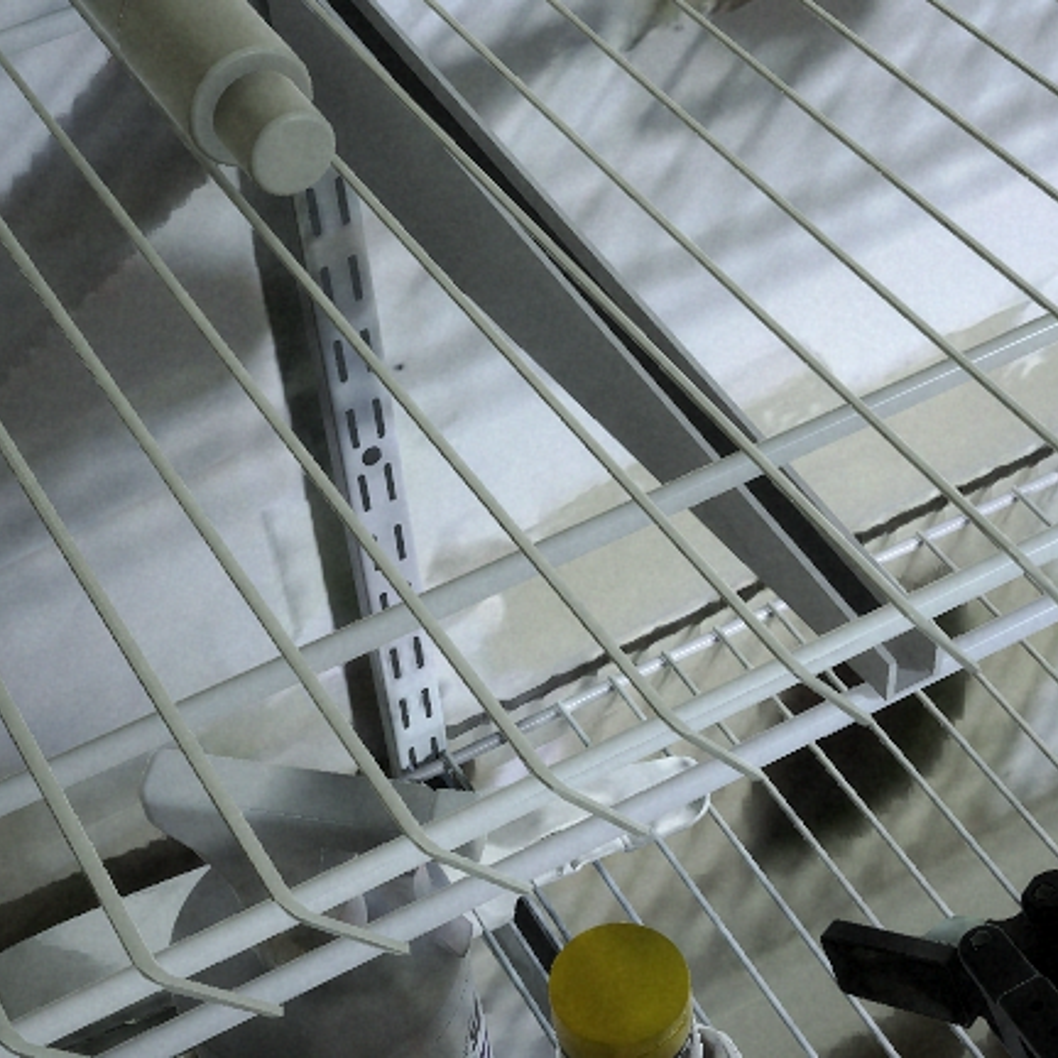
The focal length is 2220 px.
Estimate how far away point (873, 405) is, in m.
0.461
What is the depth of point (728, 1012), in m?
1.234
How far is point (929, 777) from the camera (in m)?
1.172
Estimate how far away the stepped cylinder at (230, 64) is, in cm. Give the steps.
Actual size: about 3.2 cm
Opposite edges: (169, 116), (273, 29)
Size in the image = sqrt((273 - 169)^2 + (116 - 29)^2) = 136 px
Distance = focal length * actual size / size in the image = 2220 * 3.2 / 136 = 52.2 cm
